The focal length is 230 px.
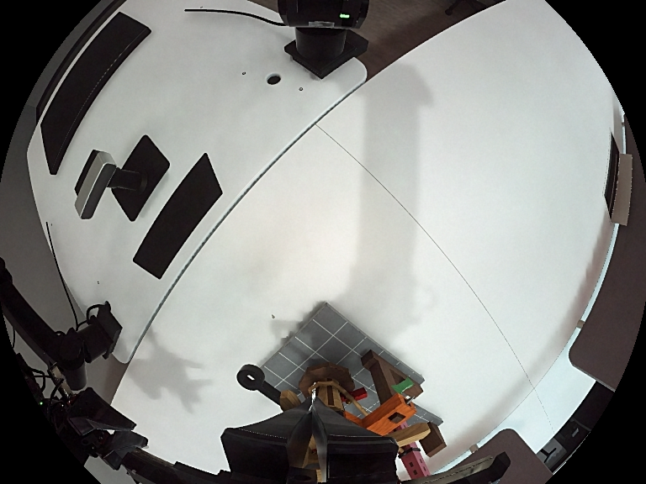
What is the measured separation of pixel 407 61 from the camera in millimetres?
237

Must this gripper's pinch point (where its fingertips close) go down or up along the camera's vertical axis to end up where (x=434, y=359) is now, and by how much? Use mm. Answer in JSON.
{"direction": "down", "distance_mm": 60}

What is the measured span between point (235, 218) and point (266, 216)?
3.9cm

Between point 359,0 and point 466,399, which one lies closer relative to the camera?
point 359,0

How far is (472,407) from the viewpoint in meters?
0.278

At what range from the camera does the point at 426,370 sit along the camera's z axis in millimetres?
269

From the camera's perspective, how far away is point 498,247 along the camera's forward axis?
0.256m

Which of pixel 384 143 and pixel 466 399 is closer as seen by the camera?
pixel 384 143

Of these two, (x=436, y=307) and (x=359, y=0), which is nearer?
(x=359, y=0)

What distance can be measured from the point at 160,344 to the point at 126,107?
0.404m

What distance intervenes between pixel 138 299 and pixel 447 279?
454 millimetres

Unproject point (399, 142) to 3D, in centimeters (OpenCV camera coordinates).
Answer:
(9.3, -12.2, 24.7)

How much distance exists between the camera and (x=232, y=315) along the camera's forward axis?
26.3 cm

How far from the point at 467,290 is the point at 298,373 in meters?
0.251

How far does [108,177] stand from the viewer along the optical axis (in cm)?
15.5

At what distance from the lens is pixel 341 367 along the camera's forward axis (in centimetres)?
23.0

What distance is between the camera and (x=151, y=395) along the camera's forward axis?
278 mm

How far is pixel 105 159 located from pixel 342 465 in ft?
0.957

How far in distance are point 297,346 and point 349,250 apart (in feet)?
0.432

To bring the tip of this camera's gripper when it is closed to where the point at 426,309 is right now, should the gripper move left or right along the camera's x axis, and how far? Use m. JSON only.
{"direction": "right", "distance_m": 0.139}

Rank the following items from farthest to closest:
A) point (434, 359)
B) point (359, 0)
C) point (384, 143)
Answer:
point (434, 359) → point (384, 143) → point (359, 0)

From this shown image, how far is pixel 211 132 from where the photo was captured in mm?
248

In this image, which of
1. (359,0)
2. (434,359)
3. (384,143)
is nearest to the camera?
(359,0)

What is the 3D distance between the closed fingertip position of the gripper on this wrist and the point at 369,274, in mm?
160

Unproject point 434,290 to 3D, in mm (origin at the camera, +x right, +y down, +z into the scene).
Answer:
(142, 62, 260)

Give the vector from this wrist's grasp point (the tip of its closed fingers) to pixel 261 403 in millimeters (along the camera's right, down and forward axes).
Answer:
(-87, 137, 145)

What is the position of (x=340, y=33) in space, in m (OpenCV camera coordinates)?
(0.019, -0.227, 0.171)
